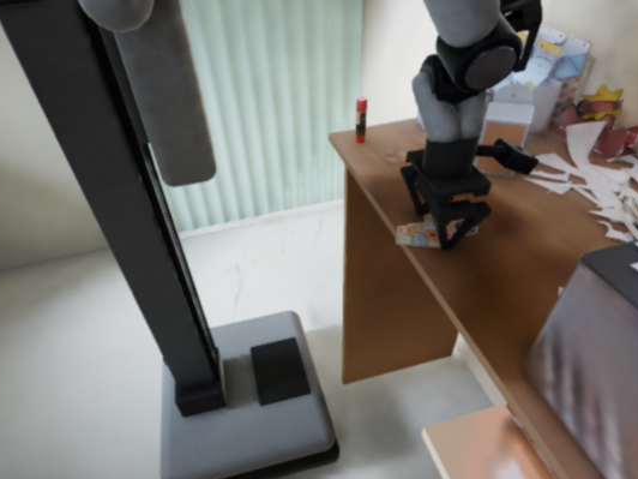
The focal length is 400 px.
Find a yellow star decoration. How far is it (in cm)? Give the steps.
Location: (608, 105)
Endpoints: (582, 94), (618, 153)
Size in the image = √((618 - 582)² + (153 - 94)²) = 69 px
True size ≈ 11.9 cm
Depth = focal length × true size / size in the image = 400 × 11.9 / 69 = 69.0 cm
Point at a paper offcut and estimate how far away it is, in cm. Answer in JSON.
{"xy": [584, 139], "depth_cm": 68.2}
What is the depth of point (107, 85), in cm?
59.3
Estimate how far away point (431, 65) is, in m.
0.440
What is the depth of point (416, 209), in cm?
58.6
